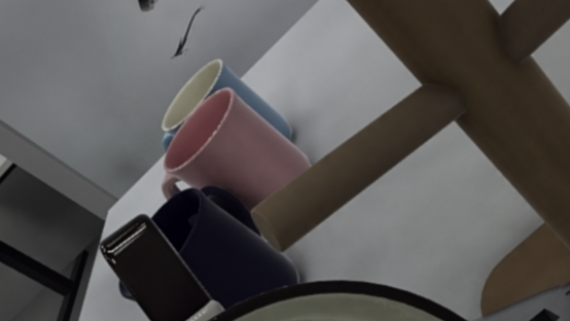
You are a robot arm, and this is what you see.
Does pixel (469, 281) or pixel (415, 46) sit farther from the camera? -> Pixel (469, 281).
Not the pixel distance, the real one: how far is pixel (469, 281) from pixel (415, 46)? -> About 18.3 cm.
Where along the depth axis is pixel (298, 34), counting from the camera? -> About 71.4 cm.
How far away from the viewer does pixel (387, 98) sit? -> About 46.9 cm.
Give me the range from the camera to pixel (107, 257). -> About 11.3 cm.
